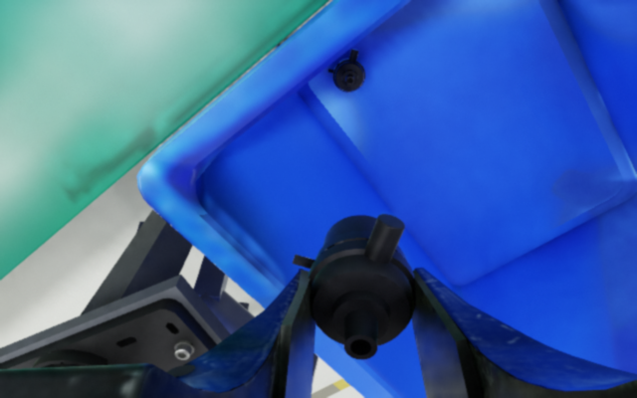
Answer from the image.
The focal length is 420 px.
**Question:** How far does the spot at 620,53 lie from the point of view of this shot, in cm?
**Answer:** 39.0cm

**Question:** Of the two, the spot at 436,115 and the spot at 156,90, which is closest to the camera?
**Answer:** the spot at 156,90

**Question:** Relative to the camera, is the spot at 349,340 nearer than the spot at 215,336?
**Answer:** yep

**Question:** i need the depth for the spot at 28,352
(in cm)
**Answer:** 29.7cm

